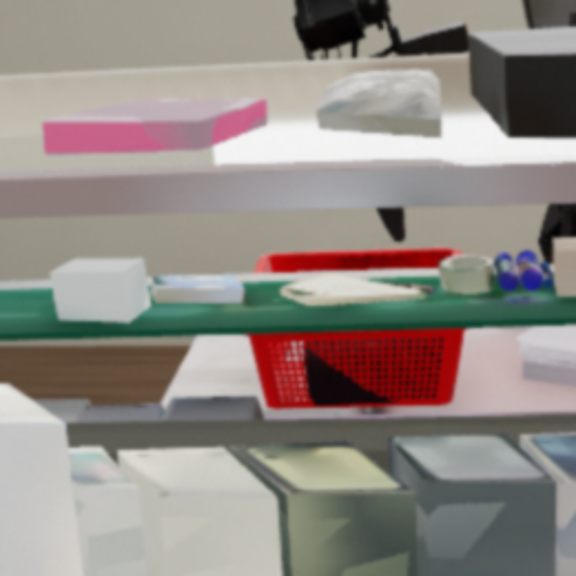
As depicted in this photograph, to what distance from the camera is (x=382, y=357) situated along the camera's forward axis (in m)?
1.234

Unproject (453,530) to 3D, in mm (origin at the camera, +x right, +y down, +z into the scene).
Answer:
(113, 166, 831)

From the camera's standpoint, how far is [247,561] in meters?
0.845

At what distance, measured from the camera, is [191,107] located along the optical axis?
672 millimetres

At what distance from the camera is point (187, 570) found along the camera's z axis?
2.799 feet

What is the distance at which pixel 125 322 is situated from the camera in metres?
1.059

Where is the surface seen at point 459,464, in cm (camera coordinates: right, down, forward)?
(12.0, 12.3, 84.8)

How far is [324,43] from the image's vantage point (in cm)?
133.3

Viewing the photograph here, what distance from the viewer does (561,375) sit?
129.1cm

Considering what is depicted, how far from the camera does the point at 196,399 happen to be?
113.7 cm

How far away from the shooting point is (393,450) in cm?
89.0
